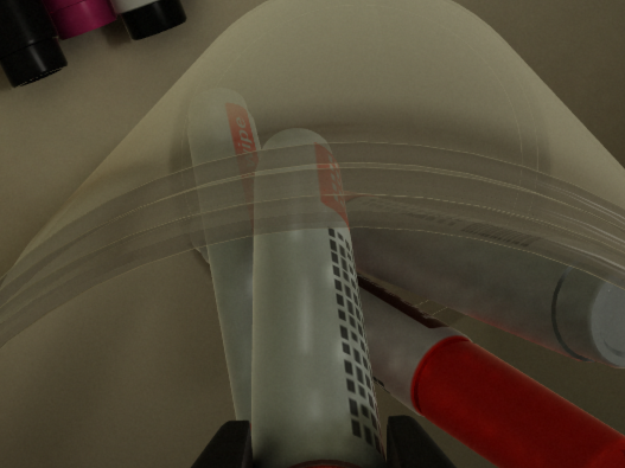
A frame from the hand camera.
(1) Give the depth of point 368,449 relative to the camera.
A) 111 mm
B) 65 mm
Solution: A
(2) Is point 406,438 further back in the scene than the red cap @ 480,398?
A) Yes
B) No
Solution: B
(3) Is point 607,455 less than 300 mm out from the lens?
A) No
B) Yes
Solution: B
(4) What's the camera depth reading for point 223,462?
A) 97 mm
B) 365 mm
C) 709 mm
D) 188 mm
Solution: A
